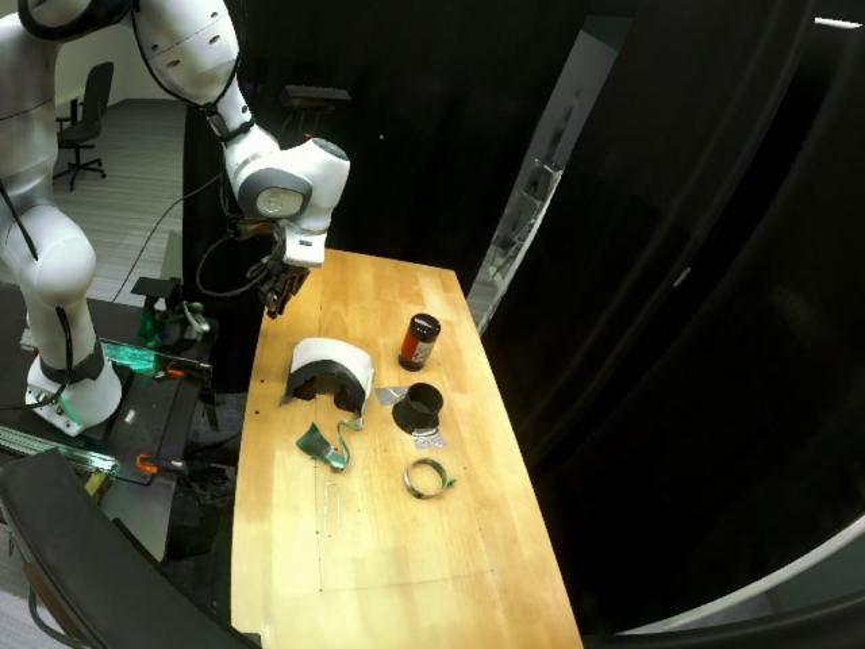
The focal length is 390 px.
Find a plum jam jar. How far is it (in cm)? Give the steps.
Pixel: (429, 327)
Endpoints: (408, 367), (429, 315)
Span in pixels = √((429 - 408)² + (367 - 315)²) = 56 px
Physical span ≈ 13.3 cm
Distance = focal length × physical span / span in pixels = 390 × 13.3 / 56 = 92.6 cm
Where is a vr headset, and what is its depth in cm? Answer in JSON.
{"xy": [303, 356], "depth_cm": 75.2}
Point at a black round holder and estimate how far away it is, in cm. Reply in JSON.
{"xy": [422, 426], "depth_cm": 78.2}
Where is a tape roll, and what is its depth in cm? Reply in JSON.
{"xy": [406, 476], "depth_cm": 68.4}
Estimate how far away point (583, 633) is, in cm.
75.5
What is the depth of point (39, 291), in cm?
27.4
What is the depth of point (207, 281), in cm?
118.5
